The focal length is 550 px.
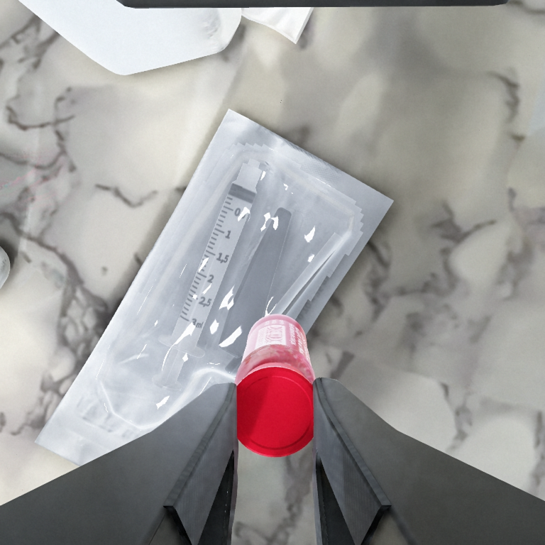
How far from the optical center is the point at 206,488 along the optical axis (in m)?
0.07

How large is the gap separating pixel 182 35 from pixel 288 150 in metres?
0.05

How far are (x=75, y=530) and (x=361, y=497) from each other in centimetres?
2.9

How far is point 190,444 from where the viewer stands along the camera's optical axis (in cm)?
6.9

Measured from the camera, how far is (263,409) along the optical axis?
0.11 metres

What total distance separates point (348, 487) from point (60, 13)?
138 mm

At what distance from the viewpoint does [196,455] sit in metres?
0.07

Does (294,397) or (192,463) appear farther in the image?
(294,397)

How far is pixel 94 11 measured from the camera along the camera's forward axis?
147mm

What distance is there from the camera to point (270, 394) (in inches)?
4.28

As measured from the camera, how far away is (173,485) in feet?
0.18

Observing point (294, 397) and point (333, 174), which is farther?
point (333, 174)

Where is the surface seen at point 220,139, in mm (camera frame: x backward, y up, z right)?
(-202, 49, -19)

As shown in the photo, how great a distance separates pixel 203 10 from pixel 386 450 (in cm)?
14.2

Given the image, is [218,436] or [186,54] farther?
[186,54]

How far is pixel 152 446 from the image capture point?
6.9 centimetres

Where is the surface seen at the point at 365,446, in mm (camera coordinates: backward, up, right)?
(-69, -22, 12)
